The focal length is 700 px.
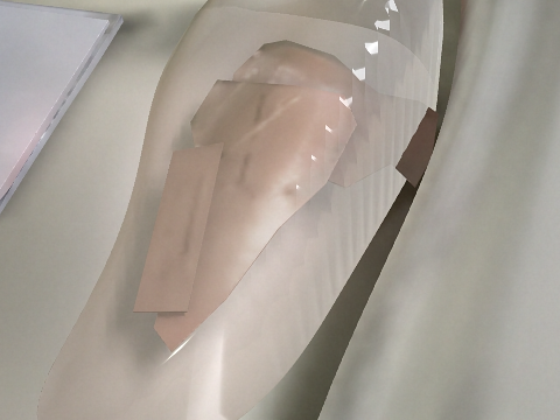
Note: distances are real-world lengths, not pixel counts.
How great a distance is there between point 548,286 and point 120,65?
309 millimetres

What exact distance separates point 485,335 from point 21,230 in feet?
0.782

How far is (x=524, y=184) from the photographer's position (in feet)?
0.734

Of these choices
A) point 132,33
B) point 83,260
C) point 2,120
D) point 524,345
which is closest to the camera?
point 524,345

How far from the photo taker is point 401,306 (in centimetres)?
24.2

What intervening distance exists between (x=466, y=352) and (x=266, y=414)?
11.0cm

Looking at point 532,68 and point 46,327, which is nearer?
point 532,68

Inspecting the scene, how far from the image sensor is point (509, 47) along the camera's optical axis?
10.92 inches

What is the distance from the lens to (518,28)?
27.9 centimetres

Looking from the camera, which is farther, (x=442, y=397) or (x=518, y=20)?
(x=518, y=20)

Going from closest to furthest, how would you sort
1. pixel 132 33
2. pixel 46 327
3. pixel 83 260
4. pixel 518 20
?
pixel 518 20 → pixel 46 327 → pixel 83 260 → pixel 132 33

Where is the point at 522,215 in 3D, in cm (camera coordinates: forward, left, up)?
(21.6, -7.4, -0.2)

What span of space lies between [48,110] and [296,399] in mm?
211

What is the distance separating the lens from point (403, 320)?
237 millimetres

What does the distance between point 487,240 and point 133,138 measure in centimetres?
22.4

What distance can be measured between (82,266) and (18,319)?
37 mm

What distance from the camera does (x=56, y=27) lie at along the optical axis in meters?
0.430

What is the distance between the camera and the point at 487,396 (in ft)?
0.610

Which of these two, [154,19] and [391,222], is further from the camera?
[154,19]

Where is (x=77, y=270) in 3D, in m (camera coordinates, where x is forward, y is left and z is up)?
(0.331, 0.096, -0.028)

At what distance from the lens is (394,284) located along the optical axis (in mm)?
251

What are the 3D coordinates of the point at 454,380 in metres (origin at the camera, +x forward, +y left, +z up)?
(0.200, -0.049, -0.048)

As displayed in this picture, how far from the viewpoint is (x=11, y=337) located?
1.009 ft
